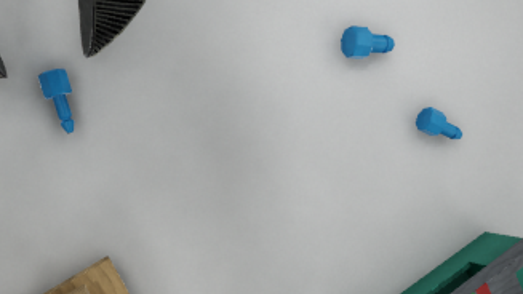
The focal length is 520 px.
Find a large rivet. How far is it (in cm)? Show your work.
Position in the image: (362, 37)
Edge pixels: (341, 42), (395, 42)
Size in the image = 395 − 341 = 54 px
True size ≈ 3.9 cm
Depth = focal length × true size / size in the image = 520 × 3.9 / 54 = 37.6 cm
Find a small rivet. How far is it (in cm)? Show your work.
Position in the image: (53, 83)
Edge pixels: (50, 70), (71, 132)
Size in the image = √((71 − 50)² + (132 − 70)²) = 65 px
True size ≈ 3.6 cm
Depth = focal length × true size / size in the image = 520 × 3.6 / 65 = 28.8 cm
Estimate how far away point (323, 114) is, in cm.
36.3
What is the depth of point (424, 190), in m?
0.391
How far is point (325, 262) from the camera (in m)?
0.357
